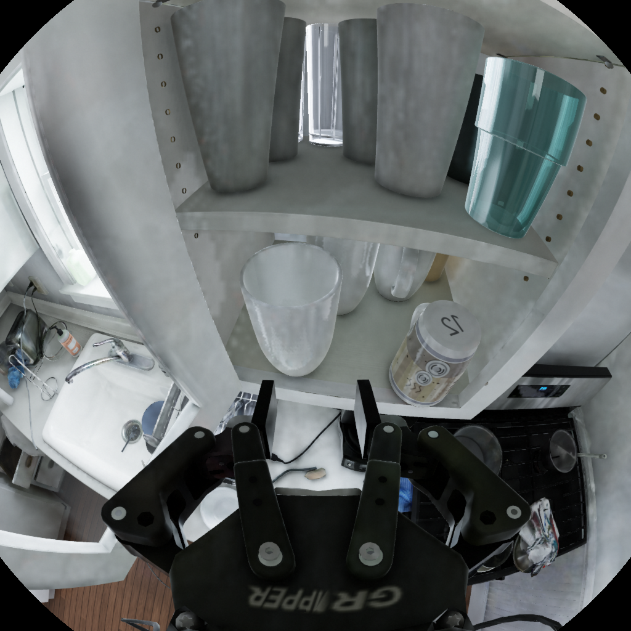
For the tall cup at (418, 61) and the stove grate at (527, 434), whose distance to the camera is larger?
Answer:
stove grate
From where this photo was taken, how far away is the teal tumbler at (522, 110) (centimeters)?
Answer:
10.6
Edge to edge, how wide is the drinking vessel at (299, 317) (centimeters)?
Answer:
8.7
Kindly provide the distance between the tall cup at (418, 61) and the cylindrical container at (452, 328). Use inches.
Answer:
9.4
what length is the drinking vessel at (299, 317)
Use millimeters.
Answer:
139
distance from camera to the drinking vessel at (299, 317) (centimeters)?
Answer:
22.7
